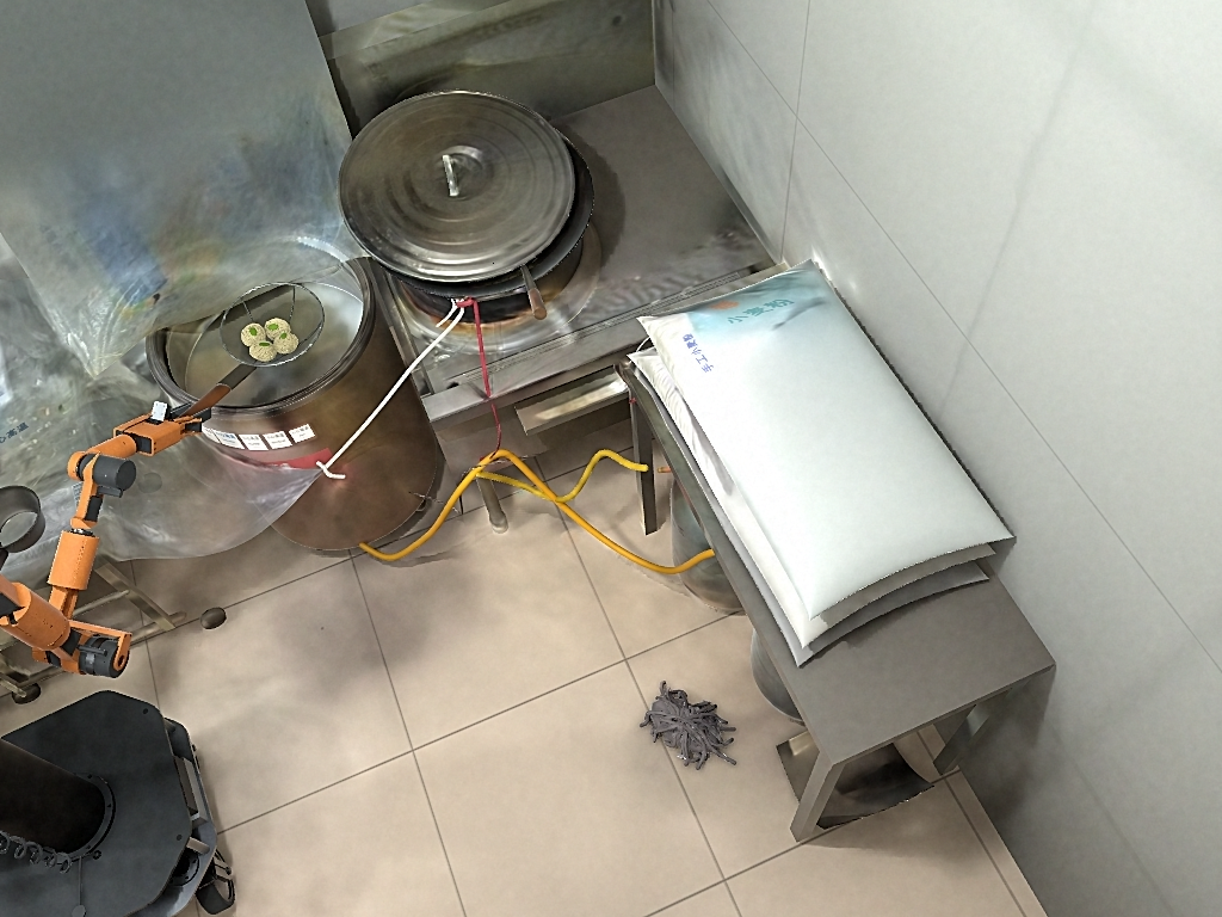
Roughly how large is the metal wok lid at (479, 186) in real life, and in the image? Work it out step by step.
Physical size ≈ 52.7 cm
Endpoints: (338, 186), (574, 186)
Apparent size = 574 − 338 = 236 px
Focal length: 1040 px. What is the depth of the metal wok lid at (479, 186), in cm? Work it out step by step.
Depth = focal length × physical size ÷ apparent size = 1040 × 52.7 ÷ 236 = 232.2 cm
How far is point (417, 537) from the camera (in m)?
2.999
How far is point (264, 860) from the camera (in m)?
2.570
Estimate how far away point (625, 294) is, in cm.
245.3
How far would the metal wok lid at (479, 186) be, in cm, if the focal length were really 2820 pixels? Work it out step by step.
Depth = focal length × physical size ÷ apparent size = 2820 × 52.7 ÷ 236 = 629.7 cm
